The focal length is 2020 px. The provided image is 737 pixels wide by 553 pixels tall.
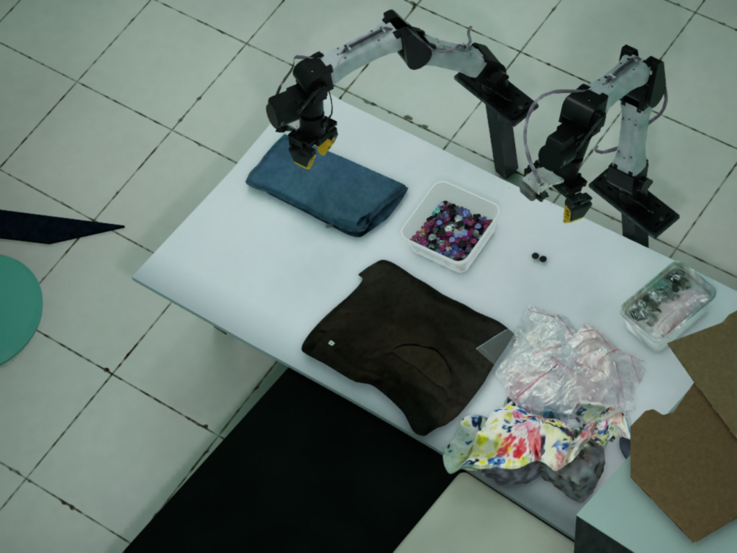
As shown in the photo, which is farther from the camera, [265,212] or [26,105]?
[26,105]

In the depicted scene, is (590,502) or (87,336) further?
(87,336)

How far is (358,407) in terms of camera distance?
4.433 meters

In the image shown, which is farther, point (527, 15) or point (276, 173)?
point (527, 15)

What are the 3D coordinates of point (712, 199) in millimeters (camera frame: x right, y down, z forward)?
(844, -190, 4967)

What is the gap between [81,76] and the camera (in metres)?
5.455

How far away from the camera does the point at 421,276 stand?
457.7cm

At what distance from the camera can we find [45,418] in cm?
488.4

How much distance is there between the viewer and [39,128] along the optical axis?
17.640ft

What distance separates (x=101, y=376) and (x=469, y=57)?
1.190 m

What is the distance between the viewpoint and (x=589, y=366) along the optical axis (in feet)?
14.345

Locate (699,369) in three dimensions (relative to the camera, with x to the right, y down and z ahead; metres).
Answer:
(0.688, 0.192, 4.200)

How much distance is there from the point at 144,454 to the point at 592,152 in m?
1.352

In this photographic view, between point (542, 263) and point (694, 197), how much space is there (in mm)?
614

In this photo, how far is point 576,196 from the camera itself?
417.7 centimetres

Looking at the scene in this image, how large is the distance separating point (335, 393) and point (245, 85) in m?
1.208

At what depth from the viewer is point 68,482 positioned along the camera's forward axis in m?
4.780
